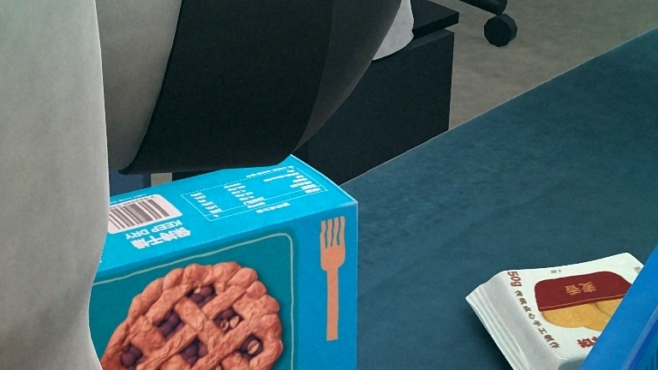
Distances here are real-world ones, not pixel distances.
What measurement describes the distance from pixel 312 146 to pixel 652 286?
0.470m

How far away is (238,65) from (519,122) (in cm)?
80.4

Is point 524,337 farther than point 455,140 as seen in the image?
No

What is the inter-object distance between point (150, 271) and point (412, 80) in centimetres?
61.4

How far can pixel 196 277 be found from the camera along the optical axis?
66.6cm

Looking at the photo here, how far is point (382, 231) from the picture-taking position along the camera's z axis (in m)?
1.004

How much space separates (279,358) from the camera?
70.3 cm

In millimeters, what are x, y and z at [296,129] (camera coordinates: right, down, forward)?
(-7, -11, 358)

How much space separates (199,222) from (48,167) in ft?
1.390

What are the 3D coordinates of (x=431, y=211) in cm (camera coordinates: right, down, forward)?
(5.8, 1.5, 102.6)

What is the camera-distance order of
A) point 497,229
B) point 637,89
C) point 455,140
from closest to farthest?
point 497,229, point 455,140, point 637,89

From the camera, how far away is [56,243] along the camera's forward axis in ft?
0.846

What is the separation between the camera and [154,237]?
66.4 centimetres

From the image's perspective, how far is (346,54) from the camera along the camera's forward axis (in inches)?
13.86

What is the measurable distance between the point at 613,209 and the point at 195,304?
0.421m

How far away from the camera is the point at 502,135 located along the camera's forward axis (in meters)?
1.115

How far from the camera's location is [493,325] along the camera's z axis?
2.935 feet

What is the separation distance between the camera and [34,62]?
244mm

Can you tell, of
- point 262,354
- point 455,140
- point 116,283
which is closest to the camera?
point 116,283

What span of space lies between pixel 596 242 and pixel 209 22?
0.689 meters

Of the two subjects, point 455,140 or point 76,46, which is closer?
point 76,46

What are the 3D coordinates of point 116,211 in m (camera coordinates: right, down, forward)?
(-0.080, 0.010, 0.682)

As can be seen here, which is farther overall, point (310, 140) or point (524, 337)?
point (310, 140)
